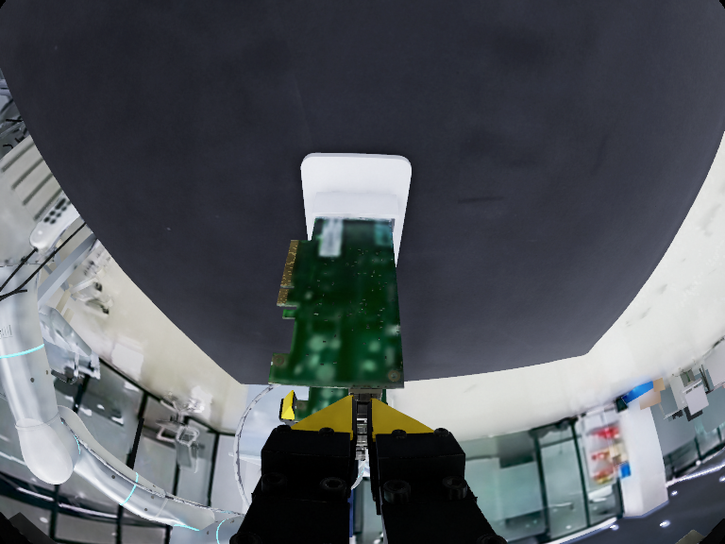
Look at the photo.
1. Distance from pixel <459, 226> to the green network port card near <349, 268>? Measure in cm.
Approximately 12.5 centimeters.
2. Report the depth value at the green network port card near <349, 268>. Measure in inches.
The camera is 7.1 inches from the green network port card near <349, 268>.
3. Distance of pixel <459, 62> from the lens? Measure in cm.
Its depth is about 15.5 centimeters.
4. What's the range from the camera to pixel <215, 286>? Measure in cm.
The depth is 32.3 centimeters.
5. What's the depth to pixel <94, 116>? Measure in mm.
161 millimeters or so.
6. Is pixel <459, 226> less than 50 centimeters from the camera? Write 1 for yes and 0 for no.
1
